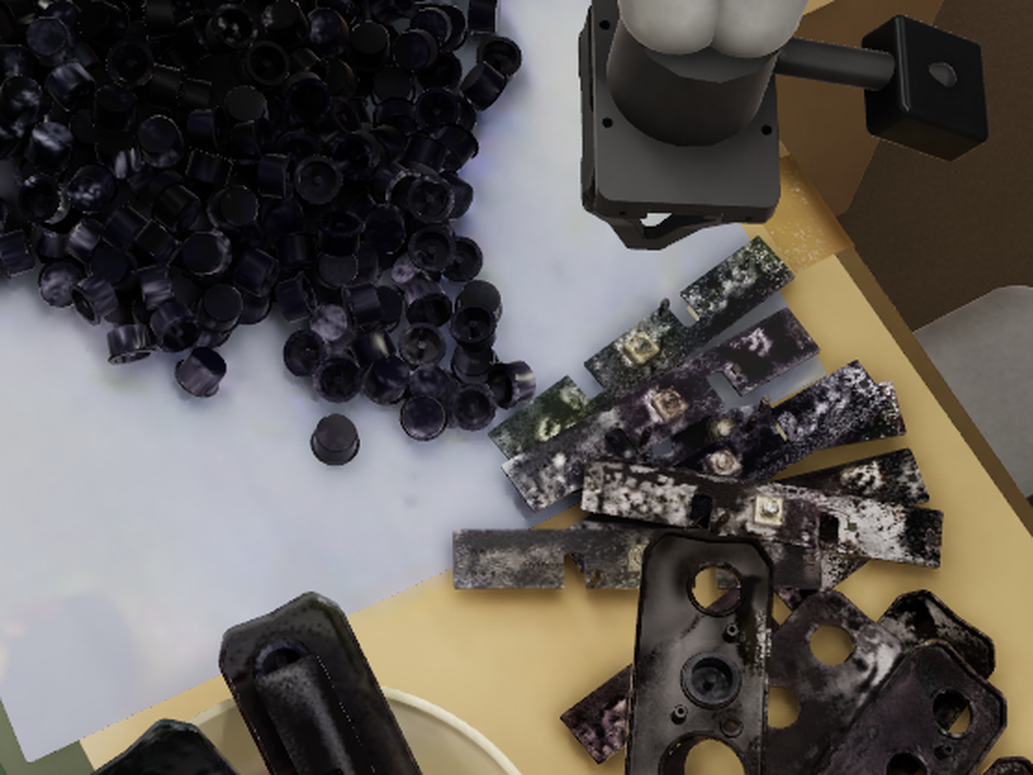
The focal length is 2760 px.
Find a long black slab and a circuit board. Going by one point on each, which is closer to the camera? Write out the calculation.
Long black slab: pixel (353, 770), depth ≈ 101.5 cm
Circuit board: pixel (915, 527), depth ≈ 115.2 cm
Depths: 101.5 < 115.2
Closer to the camera: long black slab
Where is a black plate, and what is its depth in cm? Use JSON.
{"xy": [870, 751], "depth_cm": 110.9}
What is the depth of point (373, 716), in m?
1.021
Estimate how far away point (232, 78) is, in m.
1.180
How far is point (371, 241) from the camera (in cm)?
117.1
